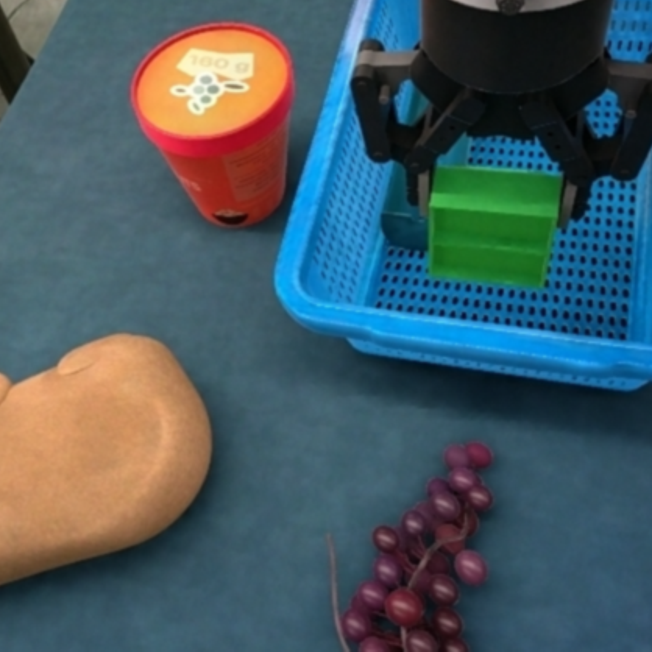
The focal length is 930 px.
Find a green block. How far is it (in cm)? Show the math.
Pixel: (492, 248)
Endpoints: (429, 218), (554, 231)
Span in the image = √((554 − 429)² + (231 − 218)²) = 126 px
Physical span ≈ 6.2 cm
Distance from the camera = focal length × physical span / span in the image = 930 × 6.2 / 126 = 45.8 cm
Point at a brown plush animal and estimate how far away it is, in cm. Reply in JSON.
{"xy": [111, 420], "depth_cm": 56.4}
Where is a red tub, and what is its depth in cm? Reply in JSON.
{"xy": [230, 180], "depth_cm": 66.7}
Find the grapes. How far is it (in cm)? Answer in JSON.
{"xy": [443, 520], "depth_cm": 55.7}
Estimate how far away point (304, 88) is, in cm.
80.3
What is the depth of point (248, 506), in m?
0.605
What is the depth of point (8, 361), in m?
0.700
